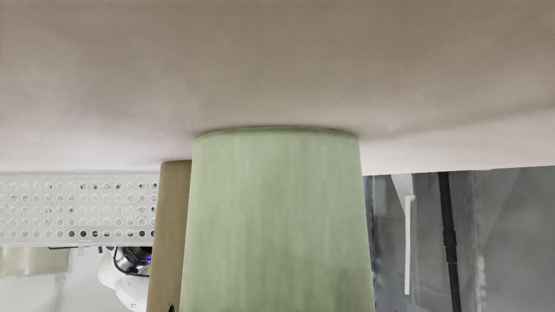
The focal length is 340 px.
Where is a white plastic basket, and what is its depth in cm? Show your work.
Location: (86, 228)
Edges: (79, 171), (79, 246)
Apparent size = 246 - 171 = 75 px
Real size: about 7.7 cm
Distance = focal length * real size / apparent size = 340 * 7.7 / 75 = 34.9 cm
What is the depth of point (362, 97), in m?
0.076
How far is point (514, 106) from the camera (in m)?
0.085
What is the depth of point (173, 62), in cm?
5.5
